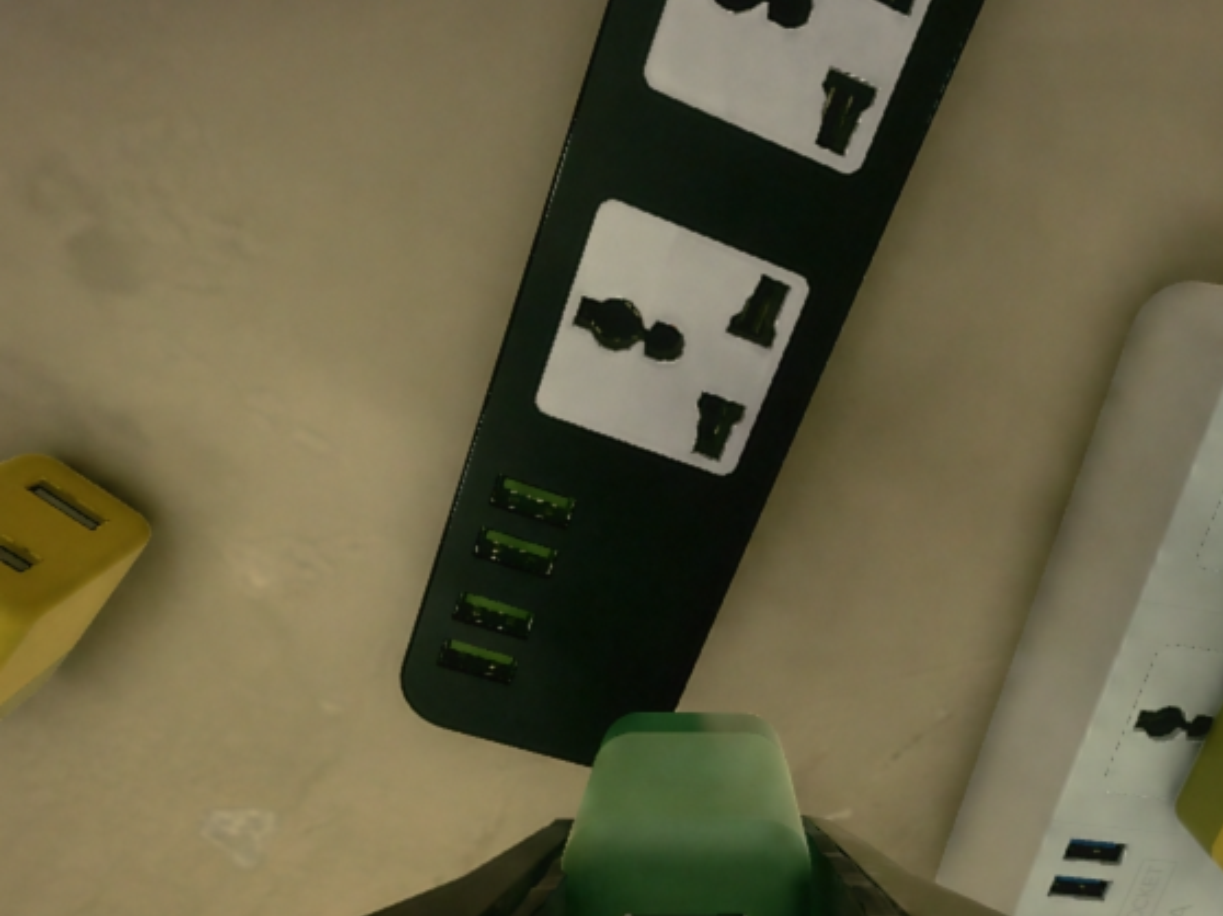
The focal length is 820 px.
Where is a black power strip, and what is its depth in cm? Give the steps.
Position in the image: (586, 419)
Edge pixels: (524, 268), (812, 394)
Size in pixels = √((812 − 524)² + (394 − 268)²) = 314 px
True size ≈ 4.8 cm
Distance = focal length × true size ÷ size in pixels = 820 × 4.8 ÷ 314 = 12.5 cm
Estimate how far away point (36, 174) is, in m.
0.14
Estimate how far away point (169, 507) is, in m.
0.16
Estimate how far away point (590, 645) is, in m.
0.14
